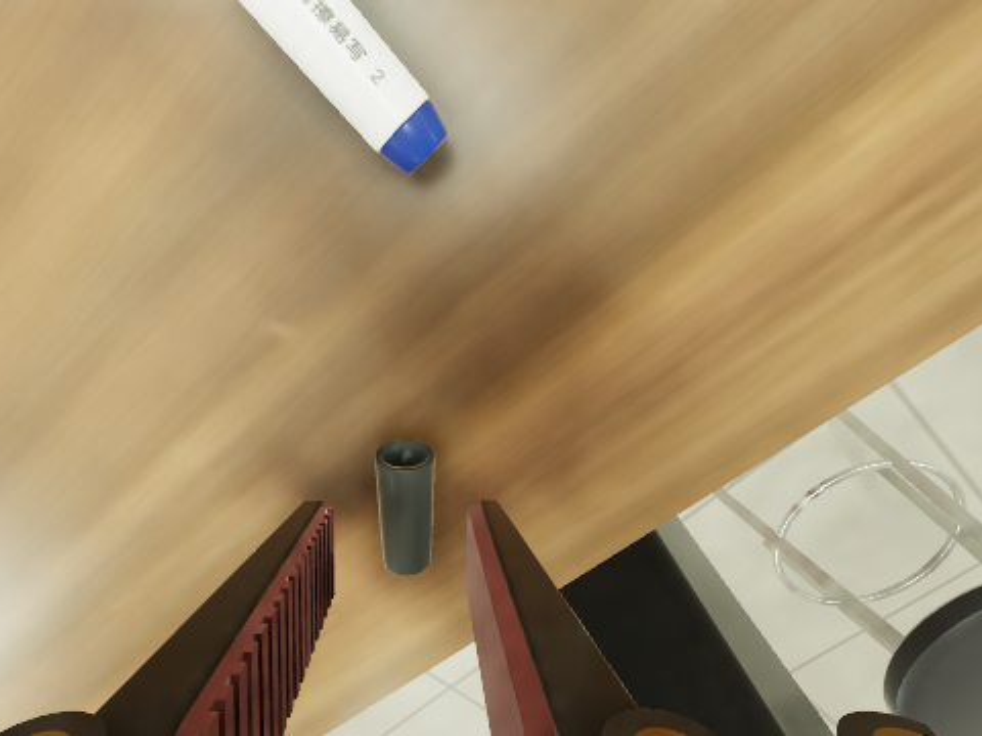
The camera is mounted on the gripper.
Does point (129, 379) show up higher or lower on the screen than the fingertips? Point (129, 379) is higher in the image.
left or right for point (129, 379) Going by the photo, left.
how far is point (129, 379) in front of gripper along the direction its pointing It's 25mm.
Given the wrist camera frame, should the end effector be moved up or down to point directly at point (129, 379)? I'd say up.
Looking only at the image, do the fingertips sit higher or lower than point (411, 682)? In the image, the fingertips appear higher than point (411, 682).
